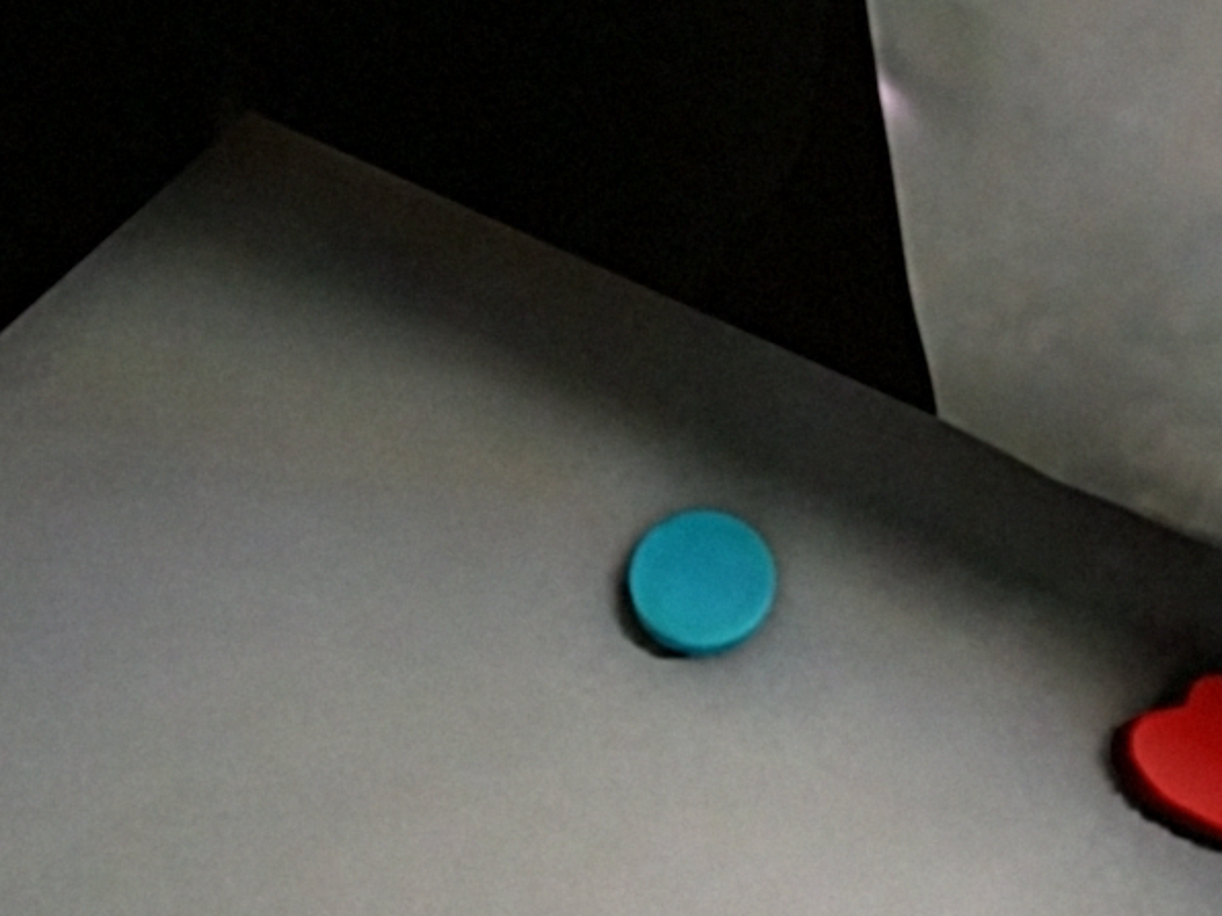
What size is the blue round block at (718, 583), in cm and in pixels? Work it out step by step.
Actual span ≈ 5.4 cm
Opposite edges: (628, 583), (773, 583)
Span in pixels = 773 − 628 = 145 px
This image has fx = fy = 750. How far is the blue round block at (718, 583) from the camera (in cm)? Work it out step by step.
Depth = focal length × actual span / span in pixels = 750 × 5.4 / 145 = 27.9 cm
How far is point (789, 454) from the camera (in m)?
0.317
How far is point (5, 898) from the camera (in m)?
0.244
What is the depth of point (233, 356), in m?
0.328
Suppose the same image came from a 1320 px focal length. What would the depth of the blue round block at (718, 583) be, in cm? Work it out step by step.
Depth = focal length × actual span / span in pixels = 1320 × 5.4 / 145 = 49.2 cm
